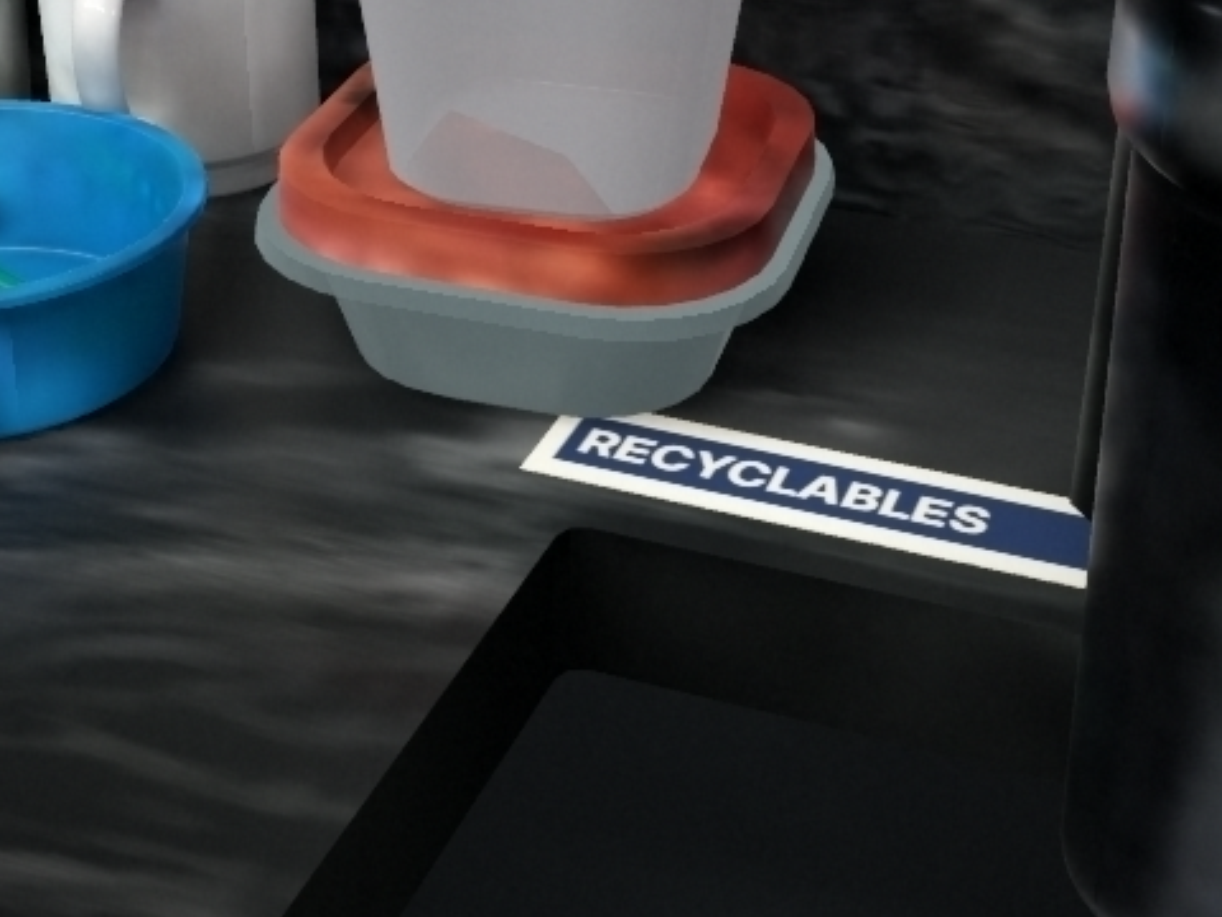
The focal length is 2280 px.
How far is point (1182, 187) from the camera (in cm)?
33.6
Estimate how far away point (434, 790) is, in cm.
47.0
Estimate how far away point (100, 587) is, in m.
0.49
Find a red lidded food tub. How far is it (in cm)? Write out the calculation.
Position in the image: (765, 169)
Opposite edges: (255, 237), (812, 241)
Size in the image = √((812 − 255)² + (241 − 237)²) = 557 px
Physical size ≈ 13.4 cm
Depth = focal length × physical size / size in the image = 2280 × 13.4 / 557 = 54.9 cm
